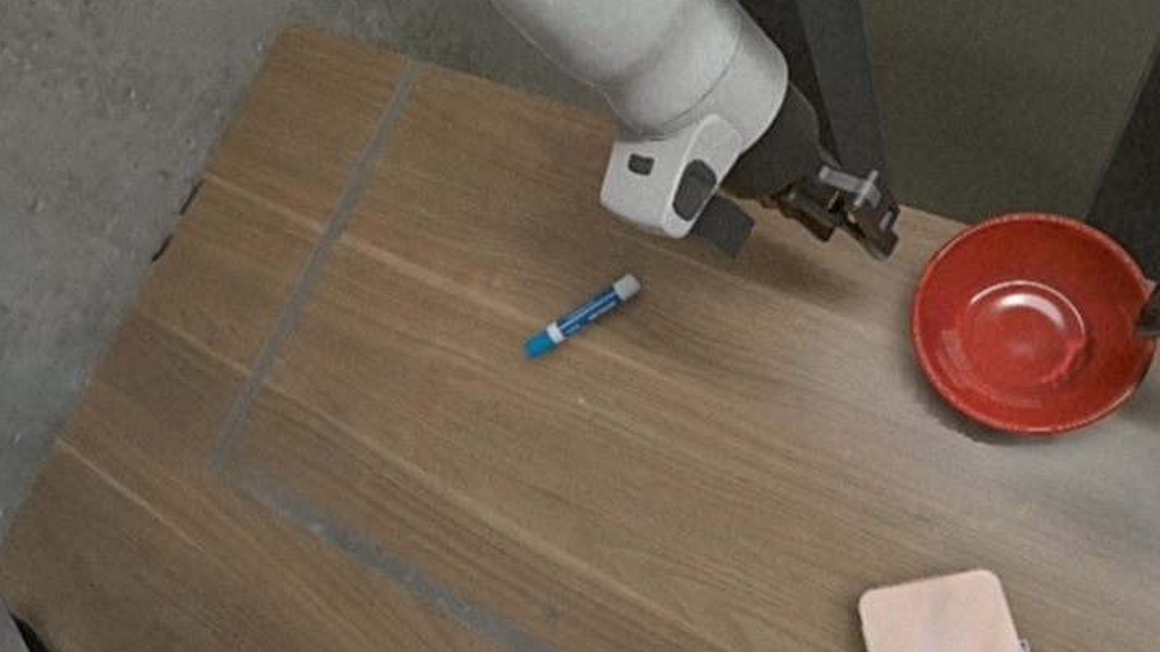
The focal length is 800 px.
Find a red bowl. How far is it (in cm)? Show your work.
Position in the image: (1014, 286)
Edge pixels: (1032, 213), (1032, 434)
Span in the image = 434 - 213 = 221 px
Physical span ~ 16.4 cm
Distance from the camera = focal length * physical span / span in the image = 800 * 16.4 / 221 = 59.4 cm
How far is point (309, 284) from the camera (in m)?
0.868
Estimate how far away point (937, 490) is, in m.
0.619
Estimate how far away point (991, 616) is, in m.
0.540
